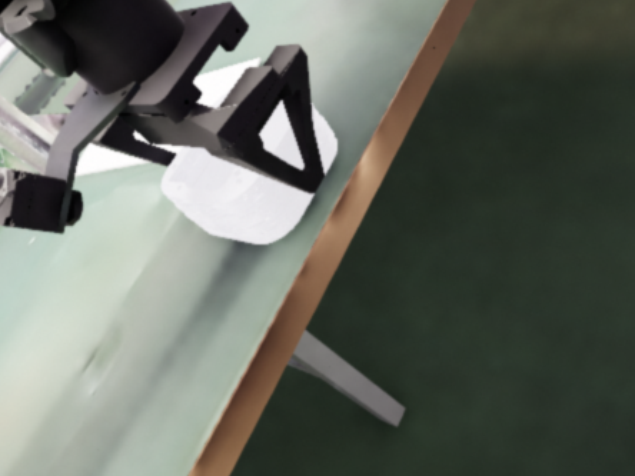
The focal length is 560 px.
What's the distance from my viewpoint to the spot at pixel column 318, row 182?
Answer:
32.5 cm
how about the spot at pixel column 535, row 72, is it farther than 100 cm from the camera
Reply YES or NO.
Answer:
YES
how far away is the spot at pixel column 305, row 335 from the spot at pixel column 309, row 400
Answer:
42.7 cm
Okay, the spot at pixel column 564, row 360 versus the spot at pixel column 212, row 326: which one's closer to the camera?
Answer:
The spot at pixel column 212, row 326
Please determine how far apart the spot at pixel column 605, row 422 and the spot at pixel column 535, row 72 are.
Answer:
89.2 cm
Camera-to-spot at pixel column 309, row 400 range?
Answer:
121.3 cm
